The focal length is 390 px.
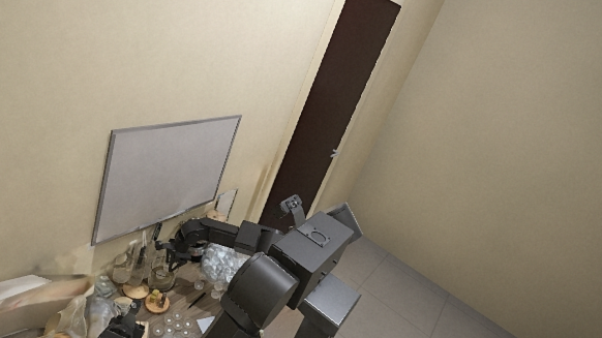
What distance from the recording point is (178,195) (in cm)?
154.4

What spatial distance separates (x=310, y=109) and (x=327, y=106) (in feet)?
0.688

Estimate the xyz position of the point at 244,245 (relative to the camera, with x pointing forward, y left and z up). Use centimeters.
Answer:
(139.2, 20.5, -27.6)

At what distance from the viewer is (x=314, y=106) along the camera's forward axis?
7.210 ft

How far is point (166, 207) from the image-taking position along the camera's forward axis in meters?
1.514

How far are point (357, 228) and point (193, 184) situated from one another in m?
0.771

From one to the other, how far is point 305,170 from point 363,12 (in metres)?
1.036

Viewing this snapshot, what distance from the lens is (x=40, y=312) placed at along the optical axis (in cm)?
113.6

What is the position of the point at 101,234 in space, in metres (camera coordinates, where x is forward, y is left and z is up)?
(1.286, 0.690, -0.227)

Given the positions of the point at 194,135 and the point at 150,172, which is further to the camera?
the point at 194,135

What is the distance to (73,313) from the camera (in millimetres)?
1100

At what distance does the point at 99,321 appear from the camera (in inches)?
47.11

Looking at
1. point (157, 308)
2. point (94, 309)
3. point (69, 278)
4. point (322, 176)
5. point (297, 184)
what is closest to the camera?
point (69, 278)

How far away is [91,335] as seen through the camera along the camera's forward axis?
115.7cm

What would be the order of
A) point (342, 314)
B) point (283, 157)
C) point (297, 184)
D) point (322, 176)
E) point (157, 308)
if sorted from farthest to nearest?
point (322, 176)
point (297, 184)
point (283, 157)
point (157, 308)
point (342, 314)

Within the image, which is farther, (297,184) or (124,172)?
(297,184)

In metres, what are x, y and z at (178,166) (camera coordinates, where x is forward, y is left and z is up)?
(1.445, 0.471, 0.008)

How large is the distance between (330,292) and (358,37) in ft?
5.302

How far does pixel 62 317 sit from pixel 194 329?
18.60 inches

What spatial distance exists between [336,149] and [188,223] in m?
1.675

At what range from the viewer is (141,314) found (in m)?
1.355

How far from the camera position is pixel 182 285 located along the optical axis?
154.3cm
